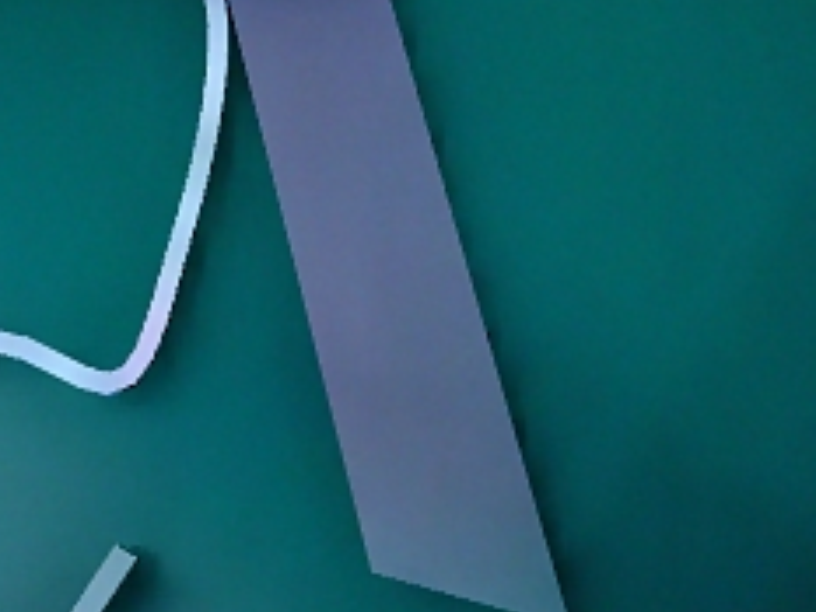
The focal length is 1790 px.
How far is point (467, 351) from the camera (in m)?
0.165
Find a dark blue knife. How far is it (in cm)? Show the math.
Location: (379, 295)
Endpoints: (241, 51), (395, 15)
Size in pixels = √((395 - 241)² + (51 - 15)²) = 158 px
Physical size ≈ 1.5 cm
Depth = focal length · physical size / size in pixels = 1790 · 1.5 / 158 = 17.0 cm
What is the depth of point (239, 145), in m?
0.173
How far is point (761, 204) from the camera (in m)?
0.172
